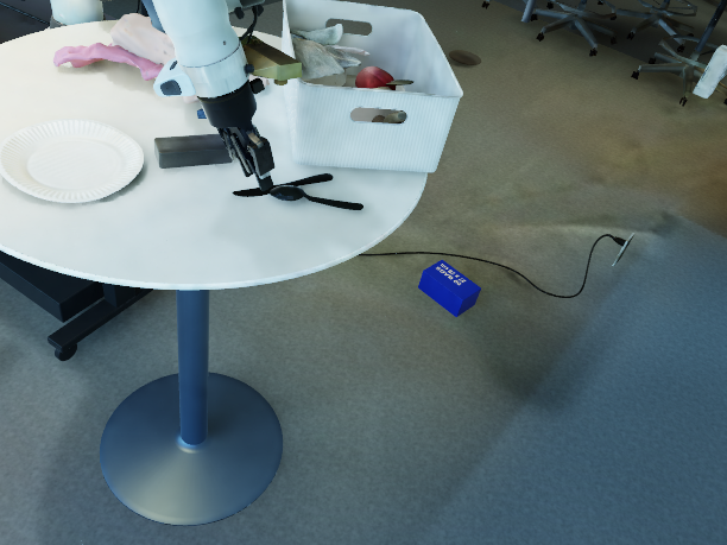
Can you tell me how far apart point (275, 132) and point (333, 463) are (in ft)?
3.69

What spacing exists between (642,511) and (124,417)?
5.376ft

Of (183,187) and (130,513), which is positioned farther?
(130,513)

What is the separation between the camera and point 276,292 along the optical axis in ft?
8.15

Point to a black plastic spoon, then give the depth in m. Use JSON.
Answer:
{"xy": [283, 192], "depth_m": 1.080}

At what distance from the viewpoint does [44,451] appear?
183.5 centimetres

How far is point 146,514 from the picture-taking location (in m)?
1.74

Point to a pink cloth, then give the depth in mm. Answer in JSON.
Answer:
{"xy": [80, 57], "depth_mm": 1262}

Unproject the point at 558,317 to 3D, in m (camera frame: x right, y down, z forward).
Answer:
(0.795, 0.185, 2.655)

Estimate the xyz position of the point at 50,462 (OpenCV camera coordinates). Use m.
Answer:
(-0.895, 0.544, 1.814)

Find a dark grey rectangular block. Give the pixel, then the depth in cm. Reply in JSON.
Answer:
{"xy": [194, 153], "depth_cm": 110.0}

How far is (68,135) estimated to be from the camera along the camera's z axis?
1110mm

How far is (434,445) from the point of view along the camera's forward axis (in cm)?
208.4

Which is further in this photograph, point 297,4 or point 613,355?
point 613,355

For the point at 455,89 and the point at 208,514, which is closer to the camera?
the point at 455,89

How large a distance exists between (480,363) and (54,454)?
1.45m

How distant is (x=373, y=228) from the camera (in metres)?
1.07

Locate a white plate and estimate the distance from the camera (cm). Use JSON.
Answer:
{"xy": [57, 166], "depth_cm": 104.9}

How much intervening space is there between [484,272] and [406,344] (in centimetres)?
59.4

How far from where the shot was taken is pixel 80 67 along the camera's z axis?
4.256ft

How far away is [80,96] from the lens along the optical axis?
4.004 ft
